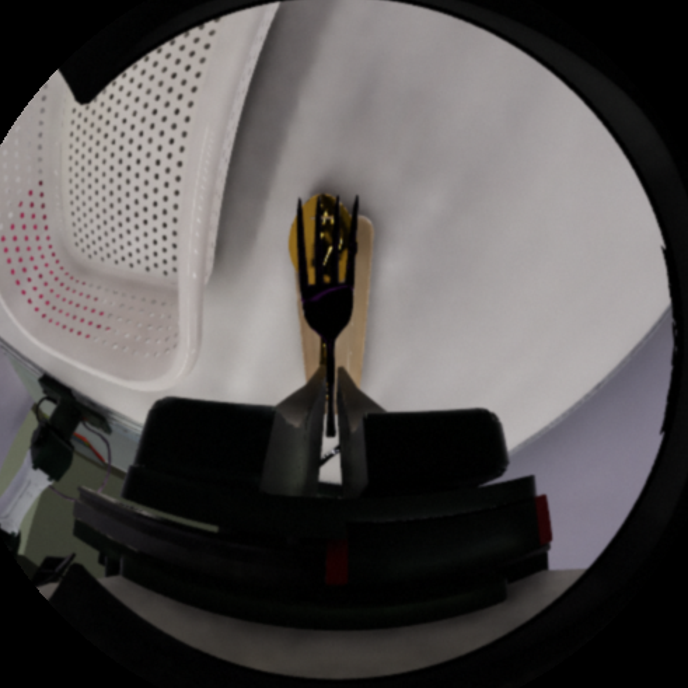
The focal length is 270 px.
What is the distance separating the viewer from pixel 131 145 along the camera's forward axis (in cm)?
10.8

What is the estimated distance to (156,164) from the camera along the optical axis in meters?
0.123

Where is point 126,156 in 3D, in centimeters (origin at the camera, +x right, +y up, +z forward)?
(-15.4, 13.3, 11.2)

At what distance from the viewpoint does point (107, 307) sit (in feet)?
0.530

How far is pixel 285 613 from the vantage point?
0.018 m

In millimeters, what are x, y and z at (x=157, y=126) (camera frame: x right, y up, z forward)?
(-121, 142, 104)

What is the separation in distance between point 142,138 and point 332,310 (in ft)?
0.594

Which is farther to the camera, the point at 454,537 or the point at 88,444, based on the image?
the point at 88,444

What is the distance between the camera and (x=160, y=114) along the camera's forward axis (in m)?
0.099

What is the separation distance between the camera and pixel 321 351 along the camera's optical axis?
214 millimetres

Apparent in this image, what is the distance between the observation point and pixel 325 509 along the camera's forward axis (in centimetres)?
2.6

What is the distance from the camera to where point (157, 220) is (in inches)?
5.92

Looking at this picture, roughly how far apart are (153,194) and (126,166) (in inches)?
1.38

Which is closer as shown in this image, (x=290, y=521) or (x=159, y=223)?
(x=290, y=521)

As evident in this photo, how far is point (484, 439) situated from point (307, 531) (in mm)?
25

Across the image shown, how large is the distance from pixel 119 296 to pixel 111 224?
0.203 ft

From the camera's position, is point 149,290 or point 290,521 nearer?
point 290,521

